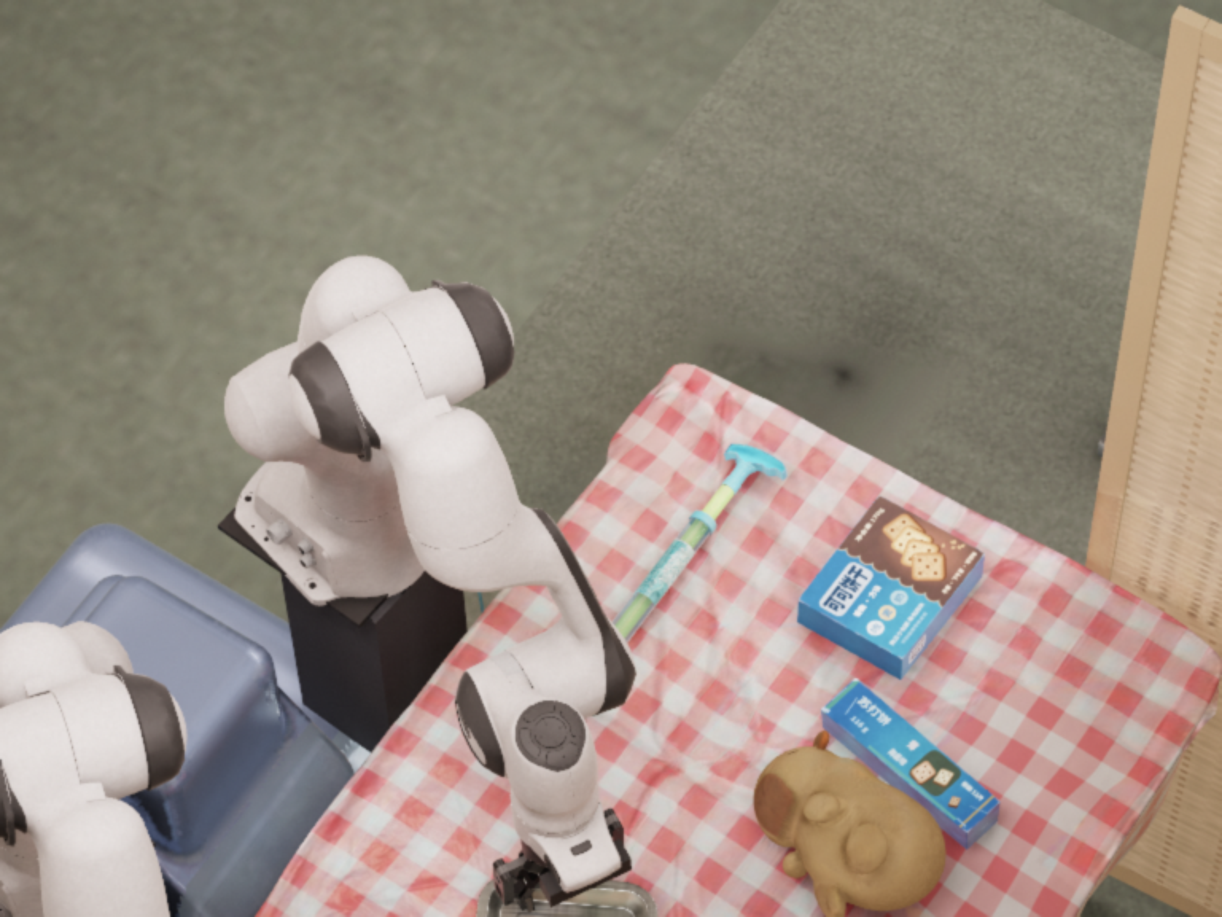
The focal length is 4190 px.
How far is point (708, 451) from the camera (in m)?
4.619
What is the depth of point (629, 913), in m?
4.324
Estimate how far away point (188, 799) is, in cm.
443.7
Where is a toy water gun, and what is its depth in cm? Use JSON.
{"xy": [677, 561], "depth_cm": 451.3}
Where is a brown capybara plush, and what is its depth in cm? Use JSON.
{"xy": [867, 865], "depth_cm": 421.7}
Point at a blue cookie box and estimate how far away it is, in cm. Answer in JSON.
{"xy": [898, 766], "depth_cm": 435.6}
